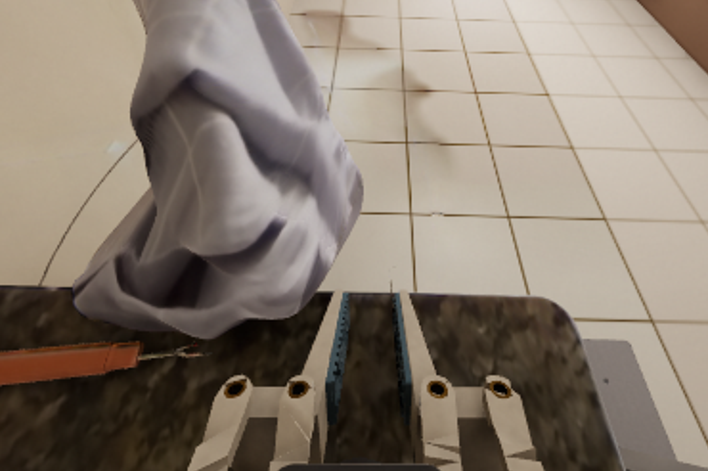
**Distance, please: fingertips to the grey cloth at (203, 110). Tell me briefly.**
Estimated at 4.7 in.

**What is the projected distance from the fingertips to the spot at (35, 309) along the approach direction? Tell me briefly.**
The spot at (35, 309): 0.7 in.

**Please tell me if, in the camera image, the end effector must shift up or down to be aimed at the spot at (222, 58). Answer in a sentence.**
Shift up, then it points at the spot at (222, 58).

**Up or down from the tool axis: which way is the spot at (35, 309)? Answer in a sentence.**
In the end effector's frame, the vertical direction toward the spot at (35, 309) is down.

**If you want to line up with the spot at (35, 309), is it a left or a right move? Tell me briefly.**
Going by the photo, left.

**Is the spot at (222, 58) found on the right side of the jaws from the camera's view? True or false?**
false

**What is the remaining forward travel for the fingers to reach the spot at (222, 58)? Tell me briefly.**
Close to 1.4 in.

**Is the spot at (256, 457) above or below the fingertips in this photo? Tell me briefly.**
In the photo, the spot at (256, 457) is below the fingertips.

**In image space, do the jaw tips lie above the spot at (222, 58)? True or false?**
False.

